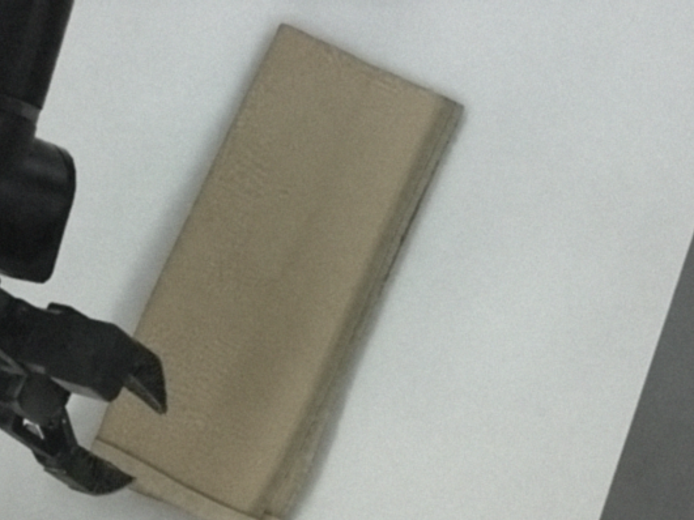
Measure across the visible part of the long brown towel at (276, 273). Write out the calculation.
Real span: about 39.9 cm
Endpoints: (176, 507), (367, 62)
Span in pixels = sqrt((367 - 176)^2 + (507 - 62)^2) = 484 px
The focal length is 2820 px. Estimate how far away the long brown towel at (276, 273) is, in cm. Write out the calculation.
Depth = focal length * real span / span in pixels = 2820 * 39.9 / 484 = 232.5 cm
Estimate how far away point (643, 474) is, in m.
3.065
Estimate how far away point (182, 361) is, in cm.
223.2
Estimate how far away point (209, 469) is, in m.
2.226
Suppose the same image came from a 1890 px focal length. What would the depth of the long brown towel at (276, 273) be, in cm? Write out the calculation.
Depth = focal length * real span / span in pixels = 1890 * 39.9 / 484 = 155.8 cm
